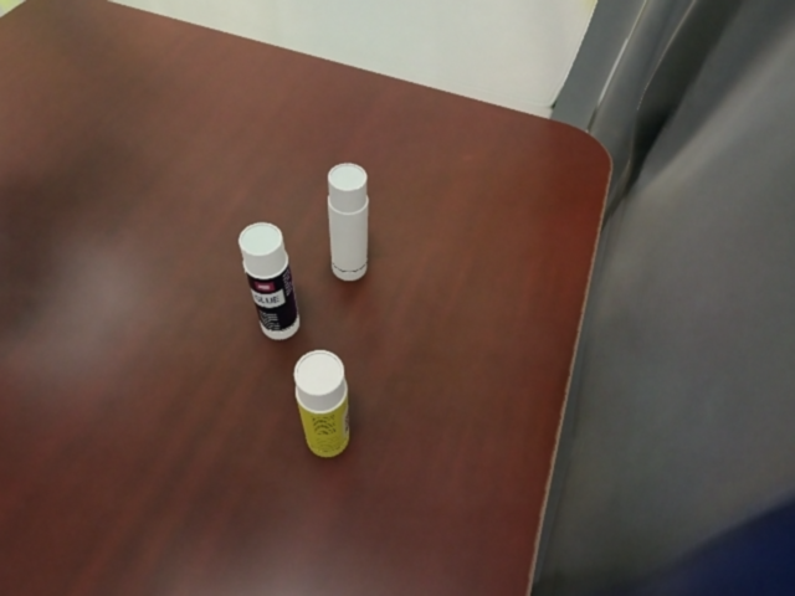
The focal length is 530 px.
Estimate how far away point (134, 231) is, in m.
0.390
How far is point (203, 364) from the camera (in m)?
0.336
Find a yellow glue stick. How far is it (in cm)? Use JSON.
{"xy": [324, 426], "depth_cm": 26.5}
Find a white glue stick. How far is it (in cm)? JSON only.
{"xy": [349, 262], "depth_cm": 35.9}
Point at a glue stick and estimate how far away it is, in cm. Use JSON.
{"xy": [265, 283], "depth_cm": 29.4}
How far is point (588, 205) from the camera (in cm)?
43.3
